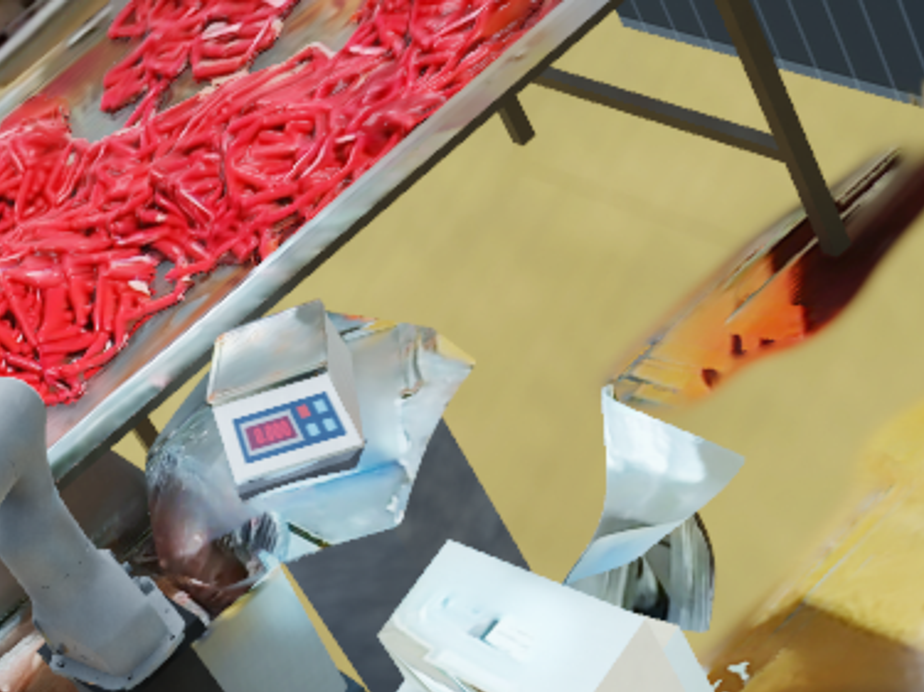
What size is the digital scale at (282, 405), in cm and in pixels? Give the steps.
Real size ≈ 22.0 cm
Opposite edges: (214, 414), (351, 369)
Size in the image = √((351 − 214)² + (414 − 369)²) = 144 px
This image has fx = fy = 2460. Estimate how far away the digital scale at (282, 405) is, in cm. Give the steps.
Depth = focal length × real size / size in the image = 2460 × 22.0 / 144 = 375.8 cm
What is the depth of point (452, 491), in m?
3.810
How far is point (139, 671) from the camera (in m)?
3.278
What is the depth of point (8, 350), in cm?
394.1
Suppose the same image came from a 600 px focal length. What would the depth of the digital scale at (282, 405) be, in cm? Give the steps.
Depth = focal length × real size / size in the image = 600 × 22.0 / 144 = 91.7 cm
